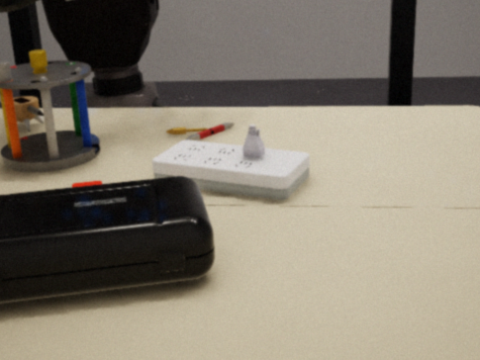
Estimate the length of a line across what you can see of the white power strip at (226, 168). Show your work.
Real span ≈ 19.1 cm
Endpoints: (152, 161), (308, 177)
Span in pixels = √((308 − 152)² + (177 − 161)²) = 157 px
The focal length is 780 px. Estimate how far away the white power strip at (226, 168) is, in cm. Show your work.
Depth = focal length × real span / span in pixels = 780 × 19.1 / 157 = 94.9 cm
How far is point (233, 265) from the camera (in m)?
0.758
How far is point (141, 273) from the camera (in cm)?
70.6
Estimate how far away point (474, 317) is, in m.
0.650
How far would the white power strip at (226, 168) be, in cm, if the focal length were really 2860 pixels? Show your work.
Depth = focal length × real span / span in pixels = 2860 × 19.1 / 157 = 347.9 cm
